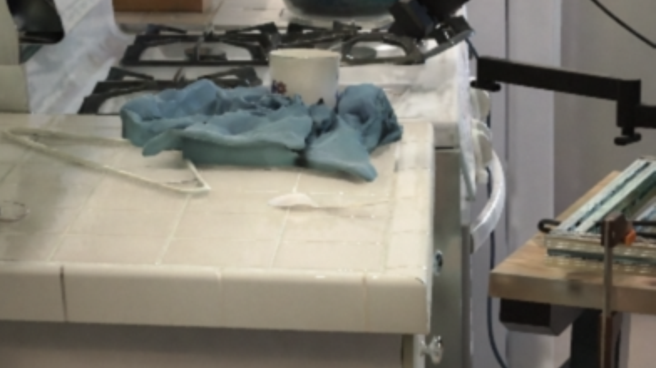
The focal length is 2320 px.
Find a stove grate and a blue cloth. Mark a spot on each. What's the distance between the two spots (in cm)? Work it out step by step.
Stove grate: pixel (312, 40), depth ≈ 329.8 cm
Blue cloth: pixel (287, 141), depth ≈ 268.8 cm
Gap across the image ≈ 11.7 cm
Depth gap = 329.8 - 268.8 = 61.0 cm
Distance = √(gap across the image² + depth gap²) = √(11.7² + 61.0²) = 62.1 cm
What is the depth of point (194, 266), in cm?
226.6
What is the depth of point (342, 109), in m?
2.825
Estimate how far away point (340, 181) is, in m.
2.643
